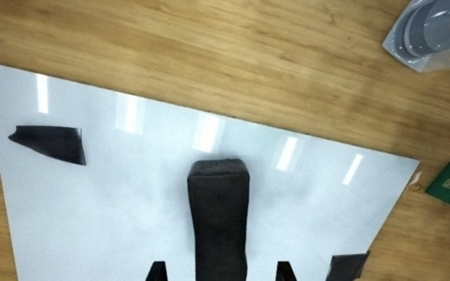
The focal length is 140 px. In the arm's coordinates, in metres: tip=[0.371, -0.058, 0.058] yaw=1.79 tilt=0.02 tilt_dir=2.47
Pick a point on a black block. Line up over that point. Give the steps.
Black block: pixel (226, 225)
Where the gripper would land: (221, 232)
Error right in the image ≈ 0.002 m
Error up in the image ≈ 0.007 m
Image right, in the arm's axes = (cos(yaw), sin(yaw)) = (cos(1.79), sin(1.79)) = (-0.217, 0.976)
Image up, in the arm's axes = (-sin(yaw), cos(yaw)) = (-0.976, -0.217)
Move = error right × image right + error up × image up = 0.002 × (-0.217, 0.976) + 0.007 × (-0.976, -0.217) = (-0.007, 0.000) m
Target = tip + move = (0.371, -0.058) + (-0.007, 0.000) = (0.364, -0.058) m
Distance to move = √((-0.007)² + 0.000²) = 0.007 m
Lined up before moving (within 0.02 m)? 0.007 < 0.02, so yes
